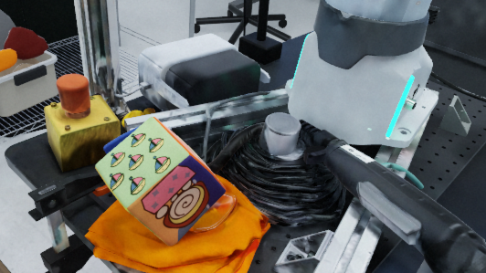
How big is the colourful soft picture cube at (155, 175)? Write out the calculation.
Physical size ≈ 11.9 cm
Endpoints: (117, 137), (199, 219)
Size in the image = √((199 - 117)² + (219 - 137)²) = 116 px
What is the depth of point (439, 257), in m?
0.357
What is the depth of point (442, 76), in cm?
81.8
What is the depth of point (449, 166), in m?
0.575
